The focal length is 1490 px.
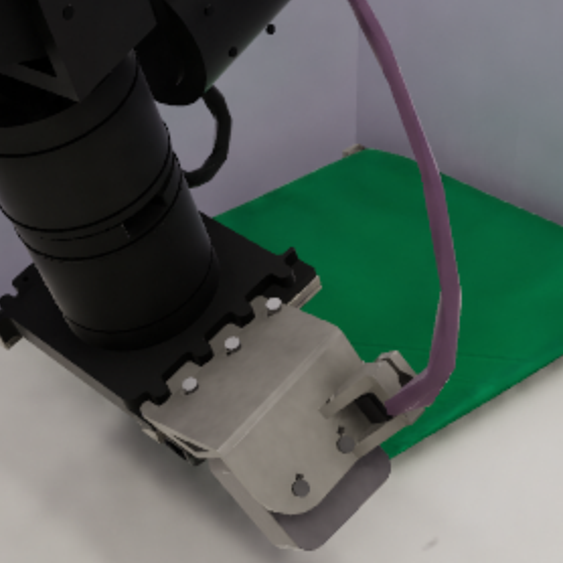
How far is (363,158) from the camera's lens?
760 mm

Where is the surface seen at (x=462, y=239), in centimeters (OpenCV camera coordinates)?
(8.5, -1.9, 70.1)

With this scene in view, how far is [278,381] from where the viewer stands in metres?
0.458

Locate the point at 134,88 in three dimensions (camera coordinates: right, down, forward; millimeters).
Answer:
(-43, -57, 442)

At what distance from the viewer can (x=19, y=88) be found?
42.8cm

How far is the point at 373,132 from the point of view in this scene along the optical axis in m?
0.809

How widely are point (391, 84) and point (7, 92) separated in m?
0.117

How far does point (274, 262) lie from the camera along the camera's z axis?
1.669 ft

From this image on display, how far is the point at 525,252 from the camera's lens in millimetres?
692

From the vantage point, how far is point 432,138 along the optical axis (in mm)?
771

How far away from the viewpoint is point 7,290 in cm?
71.1

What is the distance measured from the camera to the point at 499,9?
696 mm

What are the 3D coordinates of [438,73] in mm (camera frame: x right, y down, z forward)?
(78, -103, 748)

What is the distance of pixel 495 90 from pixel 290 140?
0.402 ft

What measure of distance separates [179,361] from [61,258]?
0.054 meters
